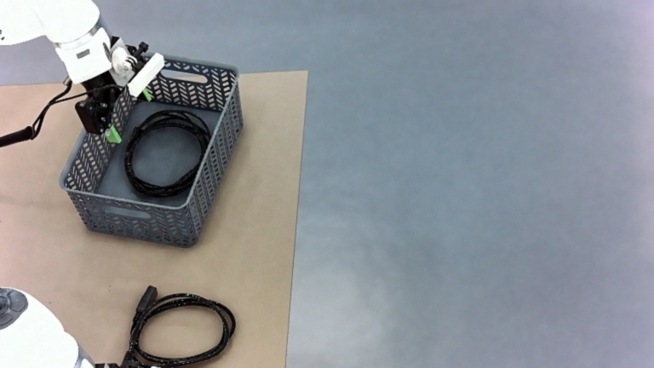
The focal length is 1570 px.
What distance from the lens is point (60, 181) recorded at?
2.53 m

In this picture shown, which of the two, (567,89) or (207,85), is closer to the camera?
(207,85)

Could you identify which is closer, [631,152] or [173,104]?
[173,104]

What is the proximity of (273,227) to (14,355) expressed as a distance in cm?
74.9

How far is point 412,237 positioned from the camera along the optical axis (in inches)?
143.58

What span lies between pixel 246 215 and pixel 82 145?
295 millimetres

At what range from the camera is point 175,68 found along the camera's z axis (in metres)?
2.69

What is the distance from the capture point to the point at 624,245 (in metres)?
3.57

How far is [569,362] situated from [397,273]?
44.7cm

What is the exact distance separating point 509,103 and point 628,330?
0.70 meters

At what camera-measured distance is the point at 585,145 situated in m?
3.76

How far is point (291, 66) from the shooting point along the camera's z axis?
4.00 meters

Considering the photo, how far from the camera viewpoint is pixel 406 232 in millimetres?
3656

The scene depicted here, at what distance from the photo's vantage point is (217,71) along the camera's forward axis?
2.66m

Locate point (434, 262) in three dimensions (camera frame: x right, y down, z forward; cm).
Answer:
(24.7, 18.1, 359.8)

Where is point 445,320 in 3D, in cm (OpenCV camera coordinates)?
(26.5, 30.5, 350.3)

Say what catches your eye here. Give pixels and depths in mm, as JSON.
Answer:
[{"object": "black coiled cable", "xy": [147, 298], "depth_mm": 2505}, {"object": "grey plastic basket", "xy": [126, 217], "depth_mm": 2631}]
